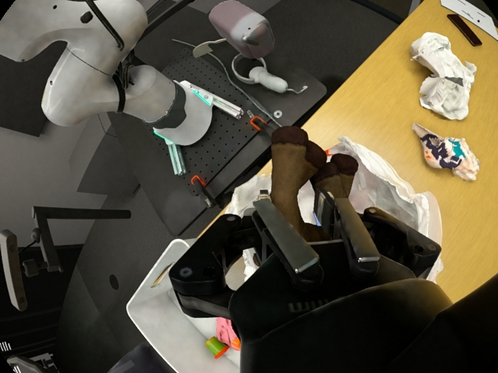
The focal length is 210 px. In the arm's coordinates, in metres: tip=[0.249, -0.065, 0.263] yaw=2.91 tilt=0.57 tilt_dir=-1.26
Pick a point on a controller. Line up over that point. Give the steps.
Controller: at (264, 76)
Where the gripper would land: (307, 204)
Error right in the image ≈ -0.080 m
Error up in the image ≈ 0.330 m
Image right, in the arm's axes = (cos(yaw), sin(yaw)) = (cos(2.91), sin(2.91)) = (-0.973, 0.230)
Image up, in the arm's axes = (-sin(yaw), cos(yaw)) = (-0.230, -0.973)
Move = error right × image right + error up × image up = -0.080 × (-0.973, 0.230) + 0.330 × (-0.230, -0.973) = (0.002, -0.339) m
Target = tip + move = (0.249, -0.065) + (0.002, -0.339) = (0.251, -0.404) m
Distance to move = √(0.002² + (-0.339)²) = 0.339 m
Lined up to begin with (within 0.02 m)? 0.339 ≥ 0.02, so no
